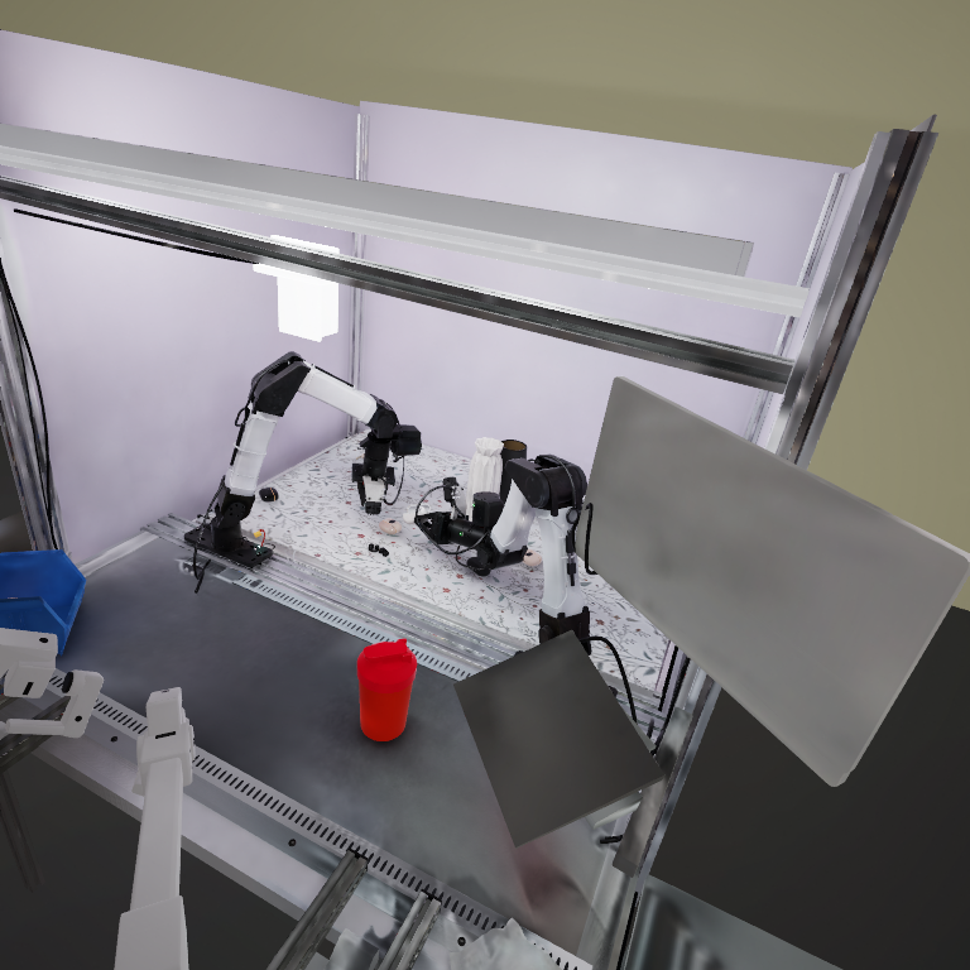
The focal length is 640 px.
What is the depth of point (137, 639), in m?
1.171
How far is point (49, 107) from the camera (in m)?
1.062
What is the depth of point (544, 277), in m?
1.714
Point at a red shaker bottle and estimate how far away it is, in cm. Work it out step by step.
Position in the image: (389, 685)
Opposite edges: (358, 690), (411, 690)
Apparent span = 411 - 358 = 53 px
Real span: about 8.2 cm
Depth = focal length * real span / apparent span = 640 * 8.2 / 53 = 99.0 cm
